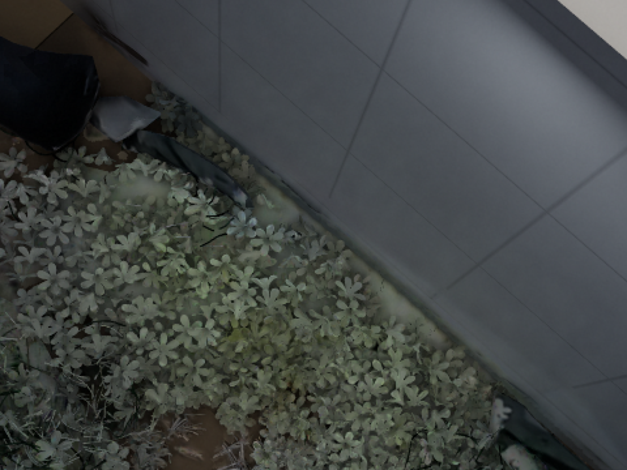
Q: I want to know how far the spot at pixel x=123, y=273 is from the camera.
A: 115.6 cm
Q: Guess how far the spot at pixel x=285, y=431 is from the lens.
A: 115.8 cm
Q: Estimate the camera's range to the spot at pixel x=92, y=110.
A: 121.8 cm
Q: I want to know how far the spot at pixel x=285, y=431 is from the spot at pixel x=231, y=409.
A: 6.3 cm
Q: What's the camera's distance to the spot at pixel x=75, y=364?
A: 113.8 cm
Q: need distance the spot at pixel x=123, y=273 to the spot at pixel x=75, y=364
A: 10.8 cm
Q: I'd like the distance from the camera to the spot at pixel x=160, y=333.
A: 115.3 cm
